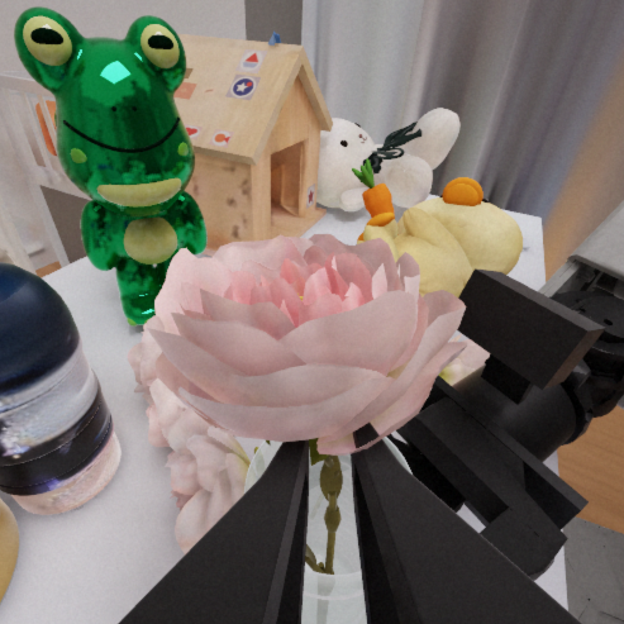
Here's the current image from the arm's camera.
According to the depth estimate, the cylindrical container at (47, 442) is 0.21 metres from the camera.
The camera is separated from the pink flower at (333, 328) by 0.08 metres.
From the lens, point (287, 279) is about 0.13 metres away.
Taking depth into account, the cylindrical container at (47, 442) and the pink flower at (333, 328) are 0.22 metres apart.
